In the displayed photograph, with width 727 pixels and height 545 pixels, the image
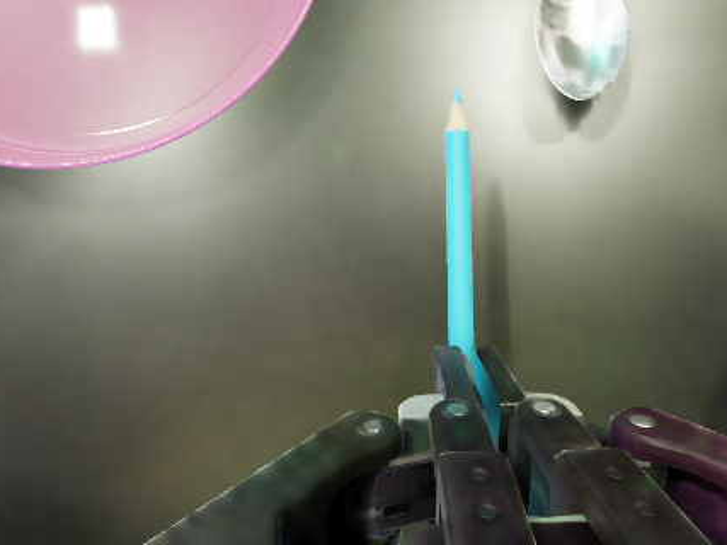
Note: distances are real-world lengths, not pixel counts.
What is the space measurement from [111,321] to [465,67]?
160mm

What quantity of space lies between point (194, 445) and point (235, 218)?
82 mm

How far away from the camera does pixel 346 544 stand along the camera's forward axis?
0.379ft

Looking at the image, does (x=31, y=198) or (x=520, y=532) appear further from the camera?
(x=31, y=198)

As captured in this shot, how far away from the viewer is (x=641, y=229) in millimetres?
211

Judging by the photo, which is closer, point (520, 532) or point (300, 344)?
point (520, 532)

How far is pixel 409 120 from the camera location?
0.214 meters

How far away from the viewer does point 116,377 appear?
206 mm

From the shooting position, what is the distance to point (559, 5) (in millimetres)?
215

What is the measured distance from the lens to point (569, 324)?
0.682 feet

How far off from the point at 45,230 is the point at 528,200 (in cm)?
17.7

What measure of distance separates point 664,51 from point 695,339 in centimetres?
10.9

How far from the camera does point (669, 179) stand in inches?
8.37

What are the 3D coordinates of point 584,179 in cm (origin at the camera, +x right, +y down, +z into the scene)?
(8.2, -3.5, 21.3)

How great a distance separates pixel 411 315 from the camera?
0.683ft

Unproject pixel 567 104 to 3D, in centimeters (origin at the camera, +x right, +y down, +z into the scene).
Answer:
(7.7, -6.3, 21.5)

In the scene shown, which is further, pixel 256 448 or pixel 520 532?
pixel 256 448
